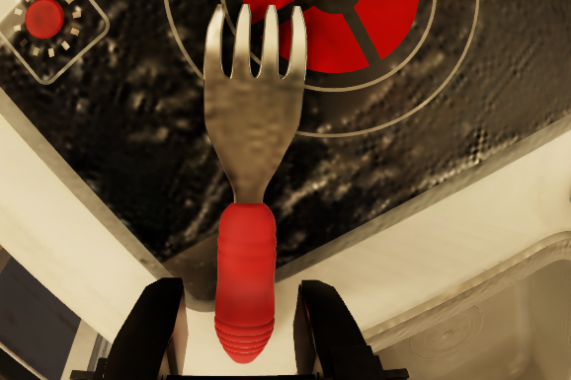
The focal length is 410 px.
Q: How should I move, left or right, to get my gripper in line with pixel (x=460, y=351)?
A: Should be right.
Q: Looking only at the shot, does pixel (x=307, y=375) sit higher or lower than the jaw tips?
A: Pixel (x=307, y=375) is lower in the shot.
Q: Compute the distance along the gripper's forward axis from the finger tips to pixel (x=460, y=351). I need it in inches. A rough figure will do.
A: 3 in ahead.
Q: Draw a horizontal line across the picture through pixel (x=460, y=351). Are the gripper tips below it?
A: No.
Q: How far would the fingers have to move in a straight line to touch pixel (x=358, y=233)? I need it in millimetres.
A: I estimate 48 mm.
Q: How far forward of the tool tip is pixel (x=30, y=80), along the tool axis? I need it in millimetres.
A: Looks like 8 mm.
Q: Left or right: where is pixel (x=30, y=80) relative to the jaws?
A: That's left.
